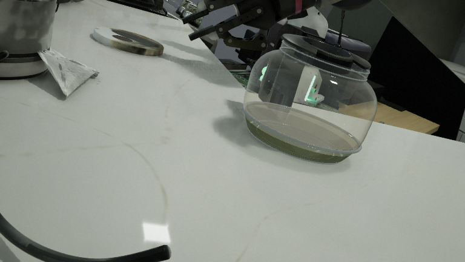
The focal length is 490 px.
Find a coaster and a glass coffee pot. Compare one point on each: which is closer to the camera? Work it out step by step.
Coaster: at (148, 47), depth ~ 67.9 cm
Glass coffee pot: at (329, 108), depth ~ 42.9 cm
Depths: 42.9 < 67.9
Closer: glass coffee pot
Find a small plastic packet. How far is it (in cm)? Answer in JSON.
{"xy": [69, 69], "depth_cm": 46.6}
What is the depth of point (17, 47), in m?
0.421
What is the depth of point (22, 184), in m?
0.279
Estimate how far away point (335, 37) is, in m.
1.500
